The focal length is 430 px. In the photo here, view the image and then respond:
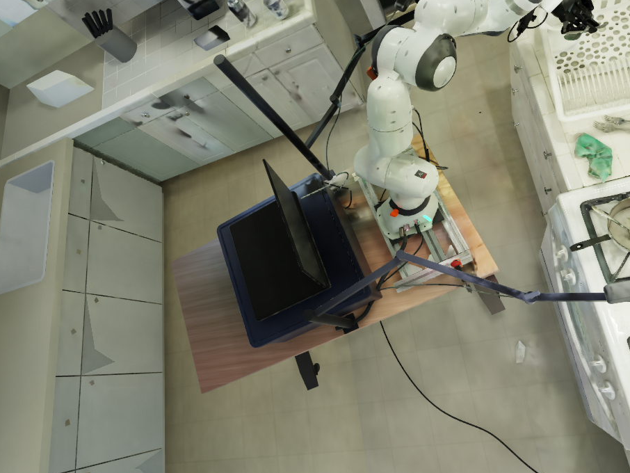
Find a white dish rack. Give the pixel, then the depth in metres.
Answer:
[555, 39], 1.402 metres

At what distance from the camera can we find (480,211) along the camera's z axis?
2.330 metres

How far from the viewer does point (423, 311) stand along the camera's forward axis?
2331mm

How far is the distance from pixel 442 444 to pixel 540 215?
125.5 centimetres

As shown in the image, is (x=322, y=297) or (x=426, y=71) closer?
(x=426, y=71)

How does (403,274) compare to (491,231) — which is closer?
(403,274)

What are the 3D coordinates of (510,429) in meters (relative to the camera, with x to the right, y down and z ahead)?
(0.925, 0.912, 2.022)

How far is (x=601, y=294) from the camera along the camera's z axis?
0.933 m

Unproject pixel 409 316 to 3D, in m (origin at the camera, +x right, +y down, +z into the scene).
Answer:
(0.522, 0.439, 2.355)

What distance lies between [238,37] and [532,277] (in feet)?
6.262

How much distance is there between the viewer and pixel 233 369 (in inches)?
66.91

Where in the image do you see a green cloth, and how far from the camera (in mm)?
[597, 168], 1273 mm

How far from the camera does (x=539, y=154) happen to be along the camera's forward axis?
5.767ft

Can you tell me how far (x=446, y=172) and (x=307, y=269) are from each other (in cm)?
154.9

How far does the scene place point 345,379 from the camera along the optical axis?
242.4cm

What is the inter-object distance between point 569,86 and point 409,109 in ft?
2.457

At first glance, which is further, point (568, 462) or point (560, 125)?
point (568, 462)

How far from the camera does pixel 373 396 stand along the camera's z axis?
233.4 centimetres

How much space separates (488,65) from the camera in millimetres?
2516

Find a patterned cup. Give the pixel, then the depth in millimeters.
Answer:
[275,2], 1942 millimeters
